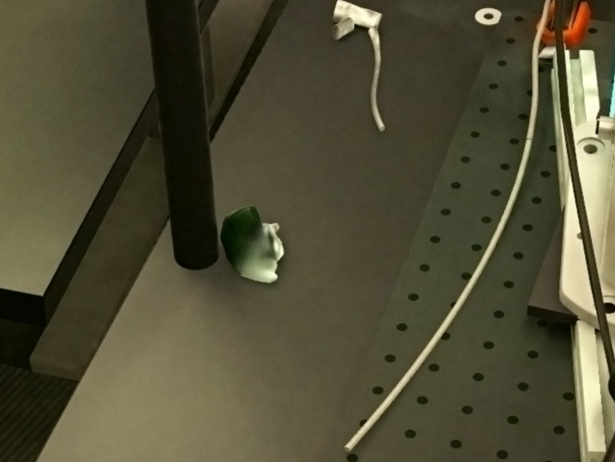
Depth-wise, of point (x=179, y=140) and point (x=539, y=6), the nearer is point (x=179, y=140).
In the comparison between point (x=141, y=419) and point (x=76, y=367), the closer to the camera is point (x=141, y=419).
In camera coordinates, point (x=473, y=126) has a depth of 115.8 cm.
